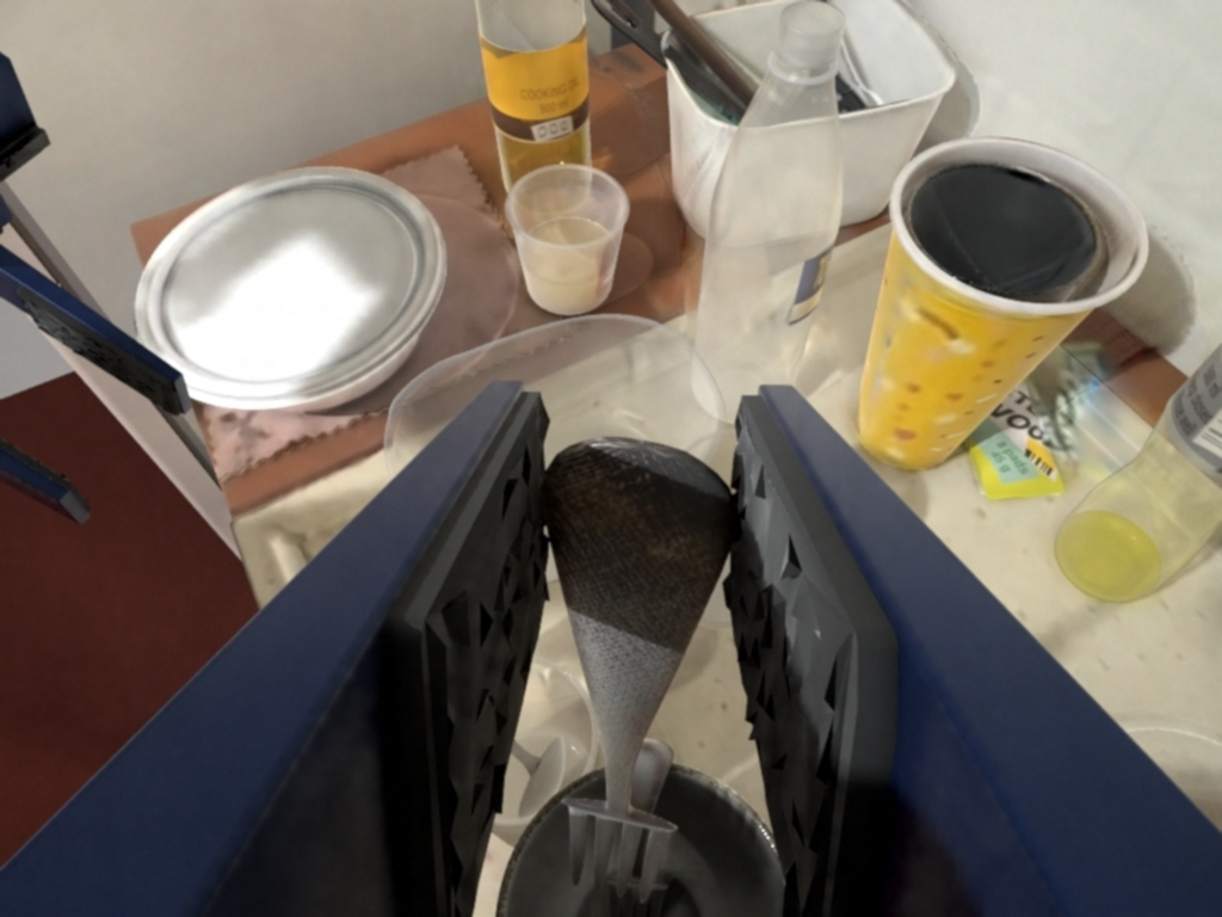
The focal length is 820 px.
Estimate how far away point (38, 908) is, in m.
0.024
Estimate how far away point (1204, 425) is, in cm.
36.4
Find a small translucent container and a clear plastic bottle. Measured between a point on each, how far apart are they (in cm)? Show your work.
Small translucent container: pixel (573, 277), depth ≈ 53.7 cm
Clear plastic bottle: pixel (789, 137), depth ≈ 37.3 cm
Offset in the image plane ≈ 11.0 cm
Depth offset = 53.7 − 37.3 = 16.4 cm
Straight-line distance = √(offset in the image plane² + depth offset²) = √(11.0² + 16.4²) = 19.7 cm
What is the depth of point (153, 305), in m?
0.516
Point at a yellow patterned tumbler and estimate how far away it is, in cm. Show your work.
Pixel: (946, 379)
Edge pixels: (889, 205), (1037, 365)
Apparent size = √((1037 − 889)² + (365 − 205)²) = 218 px
Physical size ≈ 11.0 cm
Distance from the camera = focal length × physical size / apparent size = 820 × 11.0 / 218 = 41.4 cm
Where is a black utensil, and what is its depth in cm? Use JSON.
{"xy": [650, 37], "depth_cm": 54.4}
